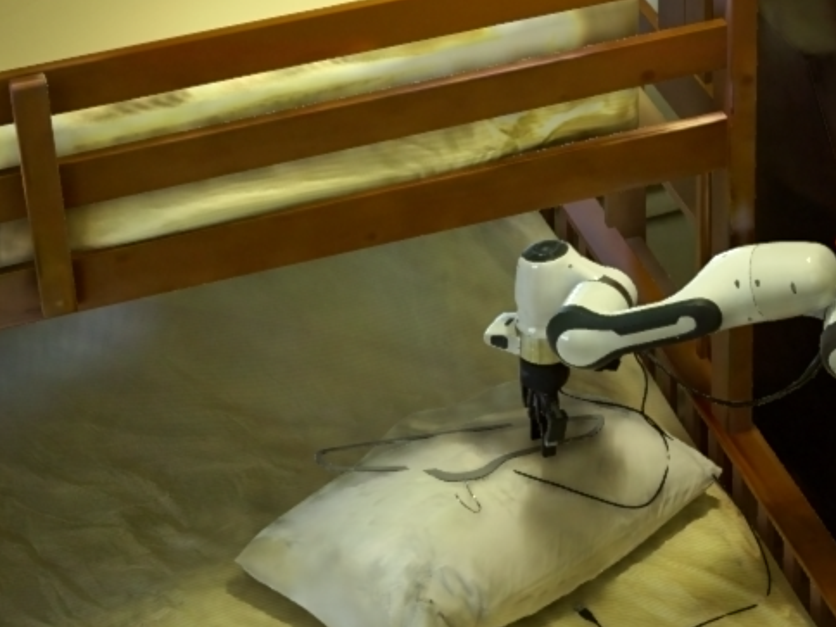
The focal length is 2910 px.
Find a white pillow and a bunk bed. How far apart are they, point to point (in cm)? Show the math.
White pillow: pixel (356, 562), depth ≈ 430.1 cm
Bunk bed: pixel (695, 45), depth ≈ 419.5 cm
Gap across the image ≈ 90.3 cm
Depth gap = 430.1 - 419.5 = 10.6 cm
Straight-line distance = √(gap across the image² + depth gap²) = √(90.3² + 10.6²) = 90.9 cm
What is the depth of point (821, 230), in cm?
537.4
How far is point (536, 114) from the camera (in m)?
4.20
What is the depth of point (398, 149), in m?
4.15
